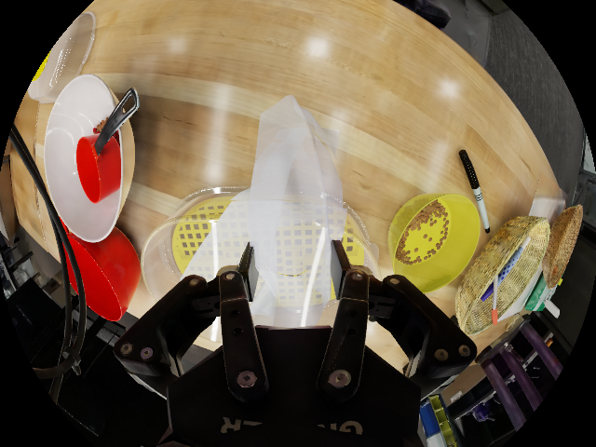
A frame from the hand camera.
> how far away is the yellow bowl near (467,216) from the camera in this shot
184 mm
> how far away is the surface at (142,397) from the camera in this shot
578 mm
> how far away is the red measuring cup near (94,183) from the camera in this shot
158 mm
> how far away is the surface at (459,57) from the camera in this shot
137 mm
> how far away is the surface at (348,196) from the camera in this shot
208 mm
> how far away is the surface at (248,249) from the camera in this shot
125 mm
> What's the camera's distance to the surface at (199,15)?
125 mm
